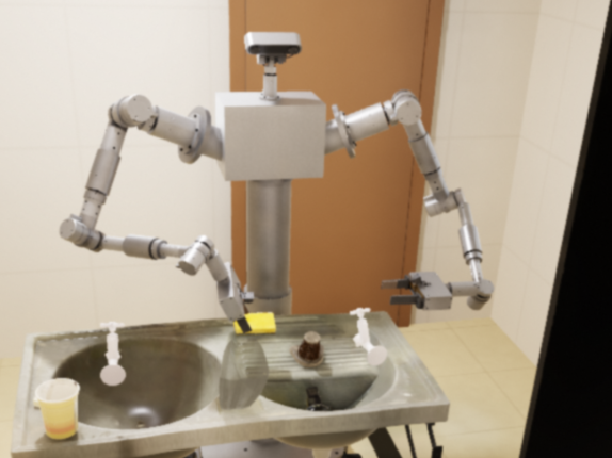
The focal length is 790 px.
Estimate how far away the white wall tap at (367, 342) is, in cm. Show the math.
Real size ≈ 10.7 cm
Edge pixels: (358, 328), (381, 363)
Apparent size = √((381 - 358)² + (363 - 328)²) = 42 px
Depth = focal length · real size / apparent size = 790 · 10.7 / 42 = 201.3 cm
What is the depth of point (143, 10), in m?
3.190
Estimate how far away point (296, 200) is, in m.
3.718
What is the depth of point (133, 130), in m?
3.402
